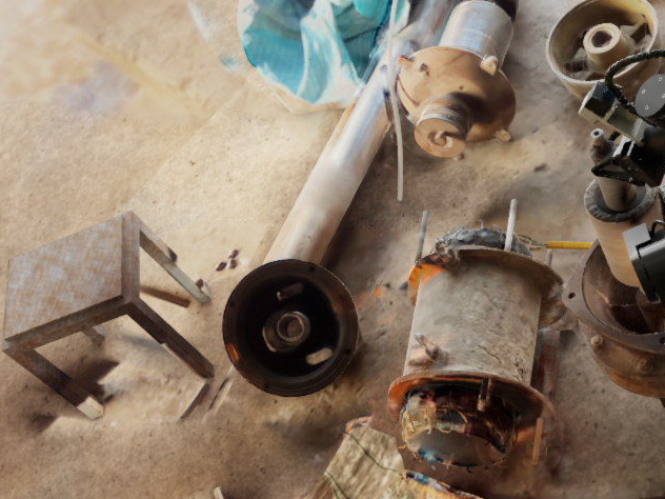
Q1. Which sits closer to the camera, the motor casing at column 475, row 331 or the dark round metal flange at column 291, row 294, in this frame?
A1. the motor casing

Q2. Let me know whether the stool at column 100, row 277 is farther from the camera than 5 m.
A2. no

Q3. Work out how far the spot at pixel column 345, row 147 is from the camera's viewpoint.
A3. 2.77 m

